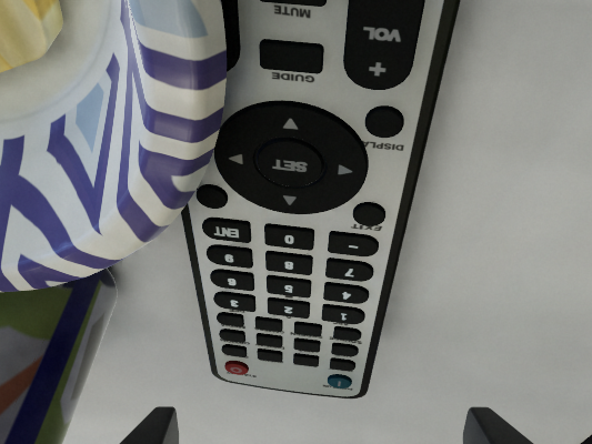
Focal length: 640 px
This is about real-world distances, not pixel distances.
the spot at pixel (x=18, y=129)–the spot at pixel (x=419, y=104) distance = 3.6 inches
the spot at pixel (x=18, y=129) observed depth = 5.7 inches
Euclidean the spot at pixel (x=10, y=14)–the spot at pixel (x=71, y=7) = 0.5 inches
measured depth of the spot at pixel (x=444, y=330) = 7.9 inches
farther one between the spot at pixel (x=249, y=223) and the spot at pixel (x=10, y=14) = the spot at pixel (x=249, y=223)
